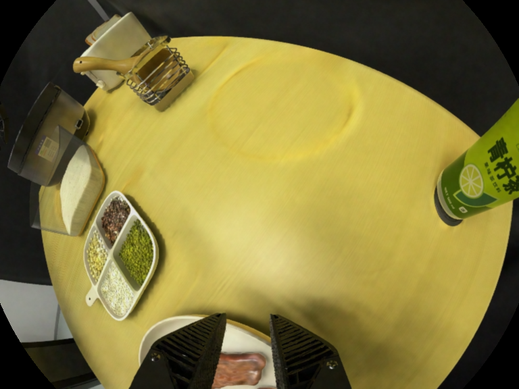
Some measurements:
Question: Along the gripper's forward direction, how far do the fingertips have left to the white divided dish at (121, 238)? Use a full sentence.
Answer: The forward offset of the white divided dish at (121, 238) from the gripper's fingertips along the gripper's pointing direction is 10.9cm.

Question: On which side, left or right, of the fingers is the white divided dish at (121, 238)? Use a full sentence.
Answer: The white divided dish at (121, 238) lies to the gripper's left.

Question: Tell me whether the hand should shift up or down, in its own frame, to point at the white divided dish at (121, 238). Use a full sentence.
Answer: For pointing at the white divided dish at (121, 238), the required vertical shift in the end effector's frame is up.

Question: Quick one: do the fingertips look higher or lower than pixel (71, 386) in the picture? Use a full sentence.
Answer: In the picture, the fingertips appear higher than pixel (71, 386).

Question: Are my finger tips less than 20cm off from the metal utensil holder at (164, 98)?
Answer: no

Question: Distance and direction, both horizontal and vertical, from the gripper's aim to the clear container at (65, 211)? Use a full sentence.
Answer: Lining the jaws up with the clear container at (65, 211) requires a translation of 32.5cm left and 4.3cm up.

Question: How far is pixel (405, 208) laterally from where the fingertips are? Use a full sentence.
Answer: The lateral move that lines the hand up with pixel (405, 208) is 16.3cm right.

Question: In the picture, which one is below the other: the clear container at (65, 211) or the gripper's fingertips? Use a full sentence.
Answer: In the picture, the gripper's fingertips are below the clear container at (65, 211).

